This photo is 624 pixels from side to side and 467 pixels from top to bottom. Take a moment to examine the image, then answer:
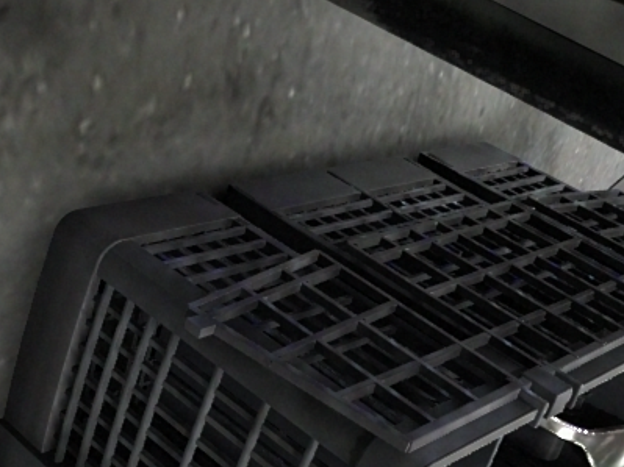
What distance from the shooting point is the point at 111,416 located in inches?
13.88

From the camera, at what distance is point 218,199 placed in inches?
13.79

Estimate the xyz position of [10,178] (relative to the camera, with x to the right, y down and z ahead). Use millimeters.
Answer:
(-71, -13, 287)

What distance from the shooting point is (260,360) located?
0.854 ft

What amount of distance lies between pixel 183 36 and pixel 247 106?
0.04 metres

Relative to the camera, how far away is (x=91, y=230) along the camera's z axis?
11.85 inches

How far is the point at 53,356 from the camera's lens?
30.8 cm

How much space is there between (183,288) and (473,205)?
140 millimetres

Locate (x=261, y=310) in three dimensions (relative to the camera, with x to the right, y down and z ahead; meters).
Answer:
(-0.012, 0.018, 0.281)

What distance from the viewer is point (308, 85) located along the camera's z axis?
0.36 metres

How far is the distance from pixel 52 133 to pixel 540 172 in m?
0.21

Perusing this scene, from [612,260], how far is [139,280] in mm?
156

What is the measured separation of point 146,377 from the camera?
0.37 metres

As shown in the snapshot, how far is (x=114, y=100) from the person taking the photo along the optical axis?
11.82 inches

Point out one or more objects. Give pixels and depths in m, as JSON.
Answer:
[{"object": "silver fork", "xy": [623, 445], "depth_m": 0.381}]
